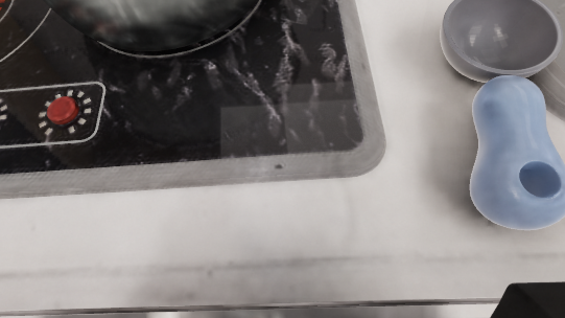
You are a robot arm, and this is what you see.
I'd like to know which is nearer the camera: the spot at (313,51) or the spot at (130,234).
The spot at (130,234).
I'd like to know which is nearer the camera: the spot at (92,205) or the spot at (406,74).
The spot at (92,205).
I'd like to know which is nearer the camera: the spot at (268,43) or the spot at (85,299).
The spot at (85,299).
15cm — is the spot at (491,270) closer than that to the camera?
Yes.
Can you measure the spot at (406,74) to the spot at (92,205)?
12.6cm.
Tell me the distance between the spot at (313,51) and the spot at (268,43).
1.9cm.
